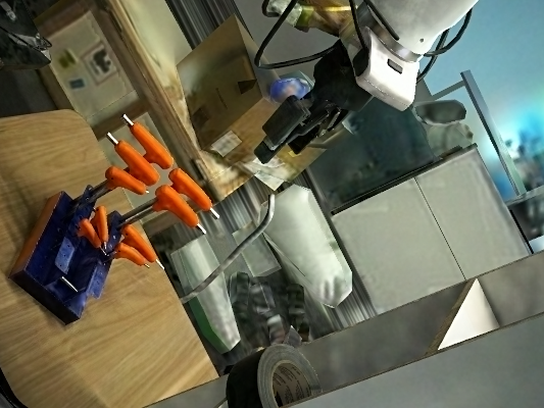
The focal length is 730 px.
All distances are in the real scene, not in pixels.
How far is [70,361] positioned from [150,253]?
0.204 m

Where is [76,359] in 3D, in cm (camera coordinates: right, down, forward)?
(-30.4, 24.1, 113.6)

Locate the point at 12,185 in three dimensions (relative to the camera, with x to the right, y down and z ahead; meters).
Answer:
(-0.416, -0.030, 1.179)

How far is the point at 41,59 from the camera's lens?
120.6cm

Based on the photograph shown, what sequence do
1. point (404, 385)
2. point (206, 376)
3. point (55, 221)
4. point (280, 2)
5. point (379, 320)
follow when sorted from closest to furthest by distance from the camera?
point (404, 385) → point (280, 2) → point (379, 320) → point (55, 221) → point (206, 376)

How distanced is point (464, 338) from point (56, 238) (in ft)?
2.258

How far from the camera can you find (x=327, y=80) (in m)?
0.802

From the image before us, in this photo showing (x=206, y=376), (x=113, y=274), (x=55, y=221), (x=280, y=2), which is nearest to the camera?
(x=280, y=2)

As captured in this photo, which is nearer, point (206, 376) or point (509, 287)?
point (509, 287)

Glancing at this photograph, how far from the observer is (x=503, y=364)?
23.85 inches

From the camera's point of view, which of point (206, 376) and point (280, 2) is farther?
point (206, 376)

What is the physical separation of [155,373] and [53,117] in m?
0.500

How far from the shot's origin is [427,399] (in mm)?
635

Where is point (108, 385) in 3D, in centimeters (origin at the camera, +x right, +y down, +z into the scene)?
(-26.2, 29.0, 117.3)

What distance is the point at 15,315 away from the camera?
107.1cm

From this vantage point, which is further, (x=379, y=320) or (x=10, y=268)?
(x=10, y=268)

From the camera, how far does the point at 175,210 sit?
3.837 ft

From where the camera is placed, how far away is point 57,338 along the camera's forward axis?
1.122 metres

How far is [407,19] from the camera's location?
735mm

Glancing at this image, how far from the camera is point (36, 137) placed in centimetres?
127.8

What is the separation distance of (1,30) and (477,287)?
0.816 metres

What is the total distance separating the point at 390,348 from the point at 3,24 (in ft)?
2.545

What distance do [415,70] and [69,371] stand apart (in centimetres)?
69.9
